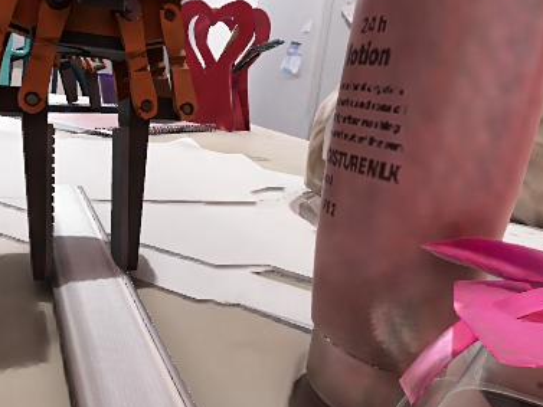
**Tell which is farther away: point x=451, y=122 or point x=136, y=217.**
Point x=136, y=217

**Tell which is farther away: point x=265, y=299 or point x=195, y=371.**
Point x=265, y=299

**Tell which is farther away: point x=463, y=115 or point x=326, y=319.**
Point x=326, y=319

